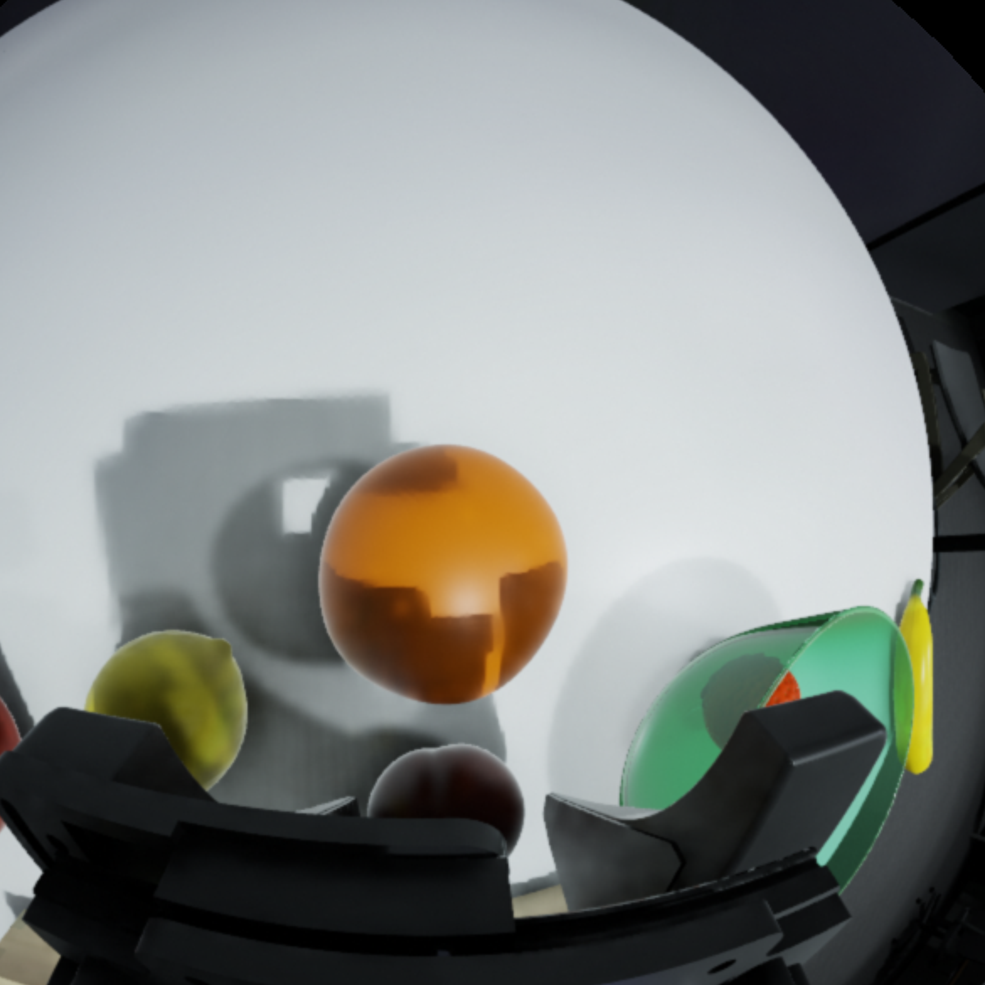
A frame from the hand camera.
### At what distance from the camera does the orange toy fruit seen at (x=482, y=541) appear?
Approx. 108 mm.

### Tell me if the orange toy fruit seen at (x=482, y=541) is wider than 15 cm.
No.

